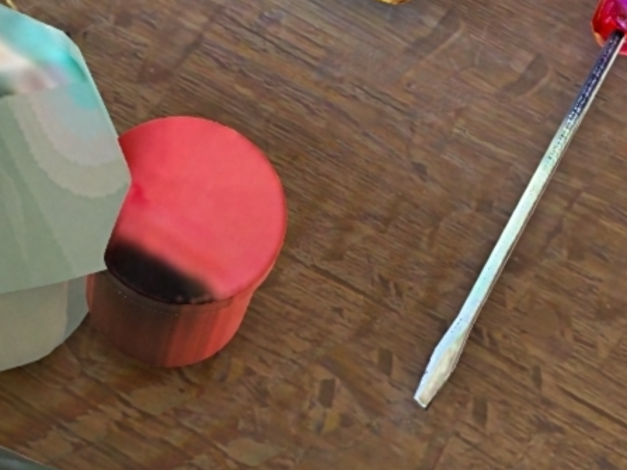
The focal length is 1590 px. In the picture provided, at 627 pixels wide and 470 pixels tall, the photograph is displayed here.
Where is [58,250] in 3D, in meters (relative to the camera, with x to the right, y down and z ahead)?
(-0.080, 0.005, 0.495)

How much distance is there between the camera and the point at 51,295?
0.517m

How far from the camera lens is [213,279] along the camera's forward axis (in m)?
0.508

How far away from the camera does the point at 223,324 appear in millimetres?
552

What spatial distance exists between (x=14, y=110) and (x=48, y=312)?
7.5cm

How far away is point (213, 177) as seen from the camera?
51.9 cm

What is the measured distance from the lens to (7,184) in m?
0.486

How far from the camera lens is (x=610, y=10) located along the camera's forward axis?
25.08 inches

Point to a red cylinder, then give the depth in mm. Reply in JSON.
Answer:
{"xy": [167, 258], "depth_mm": 507}

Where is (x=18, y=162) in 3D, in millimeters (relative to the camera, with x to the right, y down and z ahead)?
(-91, -23, 490)

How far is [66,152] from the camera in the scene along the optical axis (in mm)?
500

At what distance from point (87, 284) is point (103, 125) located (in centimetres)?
8.1

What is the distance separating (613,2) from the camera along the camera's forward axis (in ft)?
2.096
